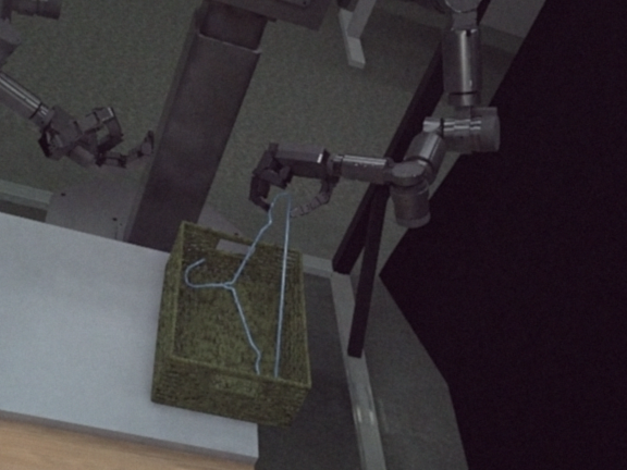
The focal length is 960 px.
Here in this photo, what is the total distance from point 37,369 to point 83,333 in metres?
0.13

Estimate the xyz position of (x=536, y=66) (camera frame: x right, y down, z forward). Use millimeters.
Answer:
(614, -464, 2644)

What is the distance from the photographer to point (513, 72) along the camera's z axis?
2.79 metres

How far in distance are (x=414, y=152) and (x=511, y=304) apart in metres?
1.00

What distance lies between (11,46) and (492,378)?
1.66 metres

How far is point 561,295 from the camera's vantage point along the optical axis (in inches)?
97.04

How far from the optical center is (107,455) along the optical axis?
1.58 metres

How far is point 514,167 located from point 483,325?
0.48 m

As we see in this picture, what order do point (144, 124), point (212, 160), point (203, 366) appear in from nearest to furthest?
1. point (203, 366)
2. point (212, 160)
3. point (144, 124)

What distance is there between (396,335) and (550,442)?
0.79m

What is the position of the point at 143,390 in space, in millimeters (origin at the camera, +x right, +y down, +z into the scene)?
(-303, 276, 1693)

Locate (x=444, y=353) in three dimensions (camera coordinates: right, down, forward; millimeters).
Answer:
(413, 372, 3009)

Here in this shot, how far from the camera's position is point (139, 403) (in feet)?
5.47

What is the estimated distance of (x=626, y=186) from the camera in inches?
92.98

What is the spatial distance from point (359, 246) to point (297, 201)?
448 millimetres

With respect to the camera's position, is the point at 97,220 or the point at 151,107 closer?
the point at 97,220

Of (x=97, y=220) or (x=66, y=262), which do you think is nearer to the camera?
(x=66, y=262)

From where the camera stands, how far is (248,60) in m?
1.94

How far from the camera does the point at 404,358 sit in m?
3.02

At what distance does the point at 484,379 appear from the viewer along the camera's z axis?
9.115 feet

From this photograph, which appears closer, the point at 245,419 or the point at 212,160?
the point at 245,419

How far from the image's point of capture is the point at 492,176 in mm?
2822

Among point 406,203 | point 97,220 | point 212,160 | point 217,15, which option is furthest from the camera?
point 97,220
